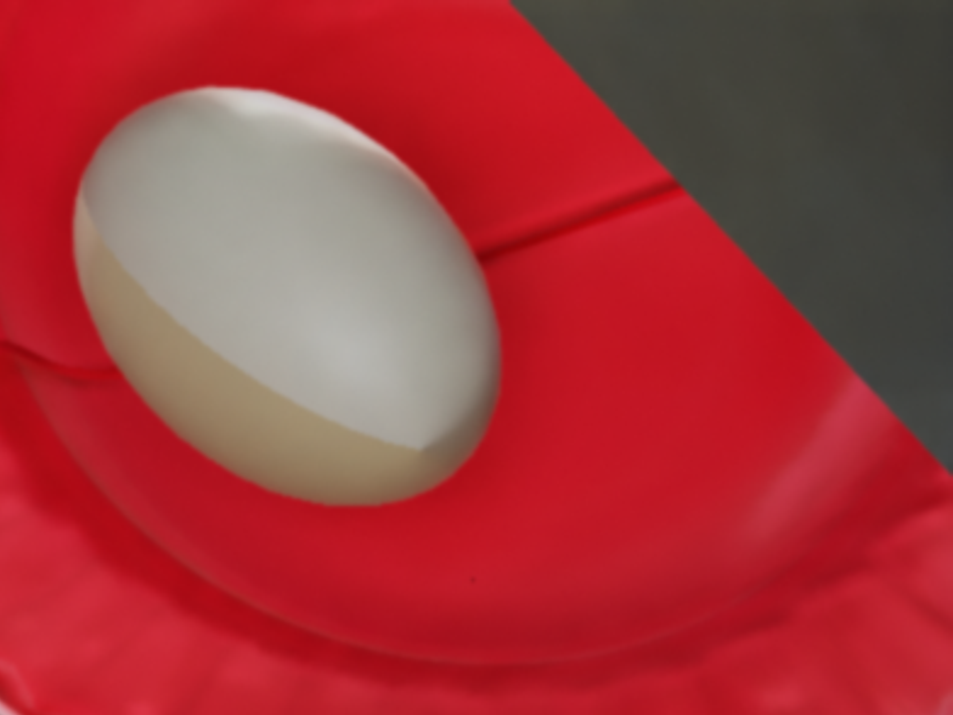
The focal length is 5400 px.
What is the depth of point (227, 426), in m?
0.58
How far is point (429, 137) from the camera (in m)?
0.63
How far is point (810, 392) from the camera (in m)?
0.61
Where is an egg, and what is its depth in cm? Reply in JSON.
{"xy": [285, 361], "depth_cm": 57.4}
